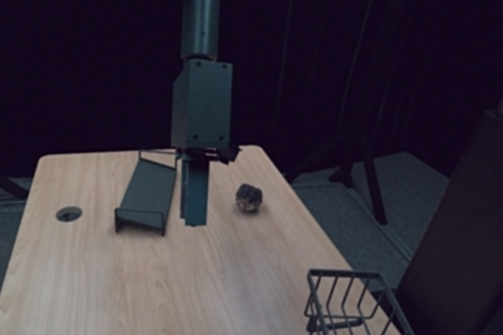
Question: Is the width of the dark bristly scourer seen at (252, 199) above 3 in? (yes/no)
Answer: No

